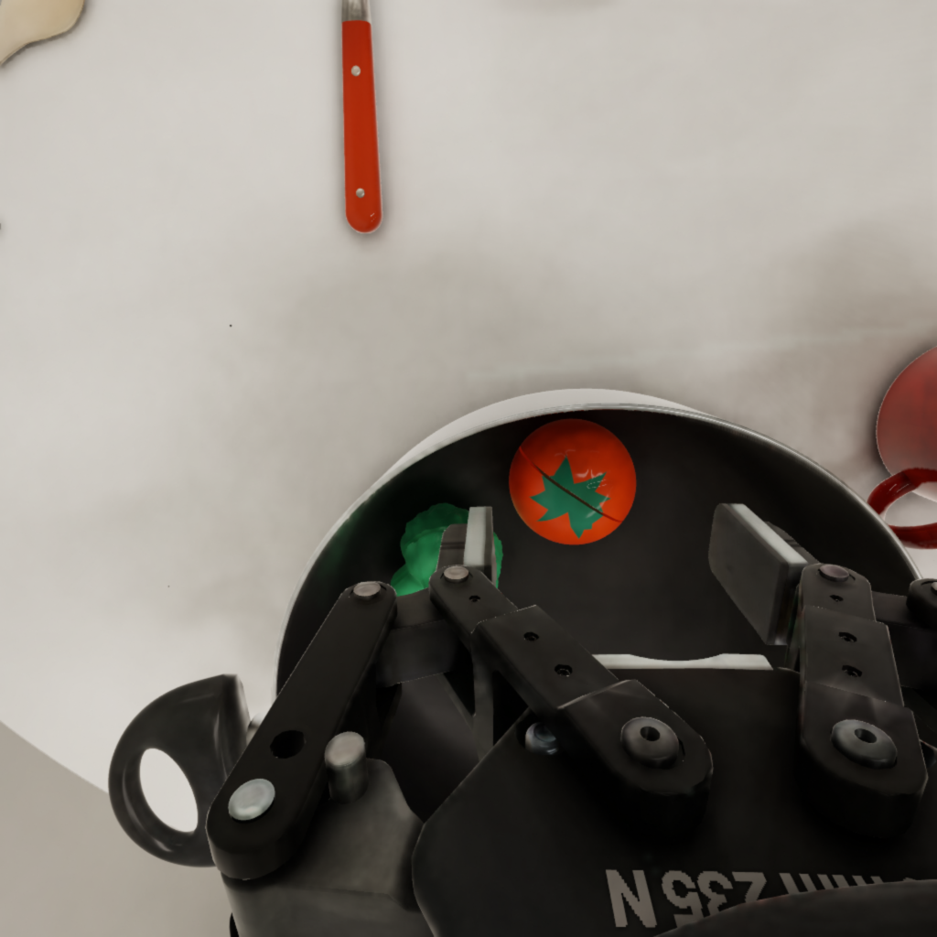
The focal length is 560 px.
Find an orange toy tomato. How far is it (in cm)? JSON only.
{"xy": [572, 495], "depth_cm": 24.4}
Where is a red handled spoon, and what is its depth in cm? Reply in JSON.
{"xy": [361, 134], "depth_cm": 25.3}
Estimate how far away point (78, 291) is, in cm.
29.0
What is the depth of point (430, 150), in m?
0.262
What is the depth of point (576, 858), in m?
0.064
